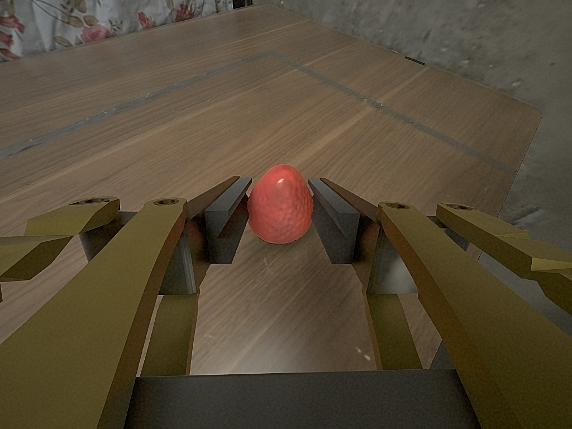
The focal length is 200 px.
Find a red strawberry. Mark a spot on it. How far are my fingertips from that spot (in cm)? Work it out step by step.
Where the fingertips would meet: pixel (279, 192), depth: about 13.2 cm
Red strawberry: pixel (283, 203), depth: about 9.7 cm
Ahead = object depth - fingertip depth = 9.7 - 13.2 = -3.5 cm
Right of the fingertips: about 0.3 cm
Down from the fingertips: about 0.9 cm
Total distance = sqrt(ahead^2 + right^2 + down^2) = sqrt((-3.5)^2 + 0.3^2 + 0.9^2) = 3.6 cm
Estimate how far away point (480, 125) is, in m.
0.320
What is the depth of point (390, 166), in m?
0.262
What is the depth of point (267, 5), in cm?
58.5
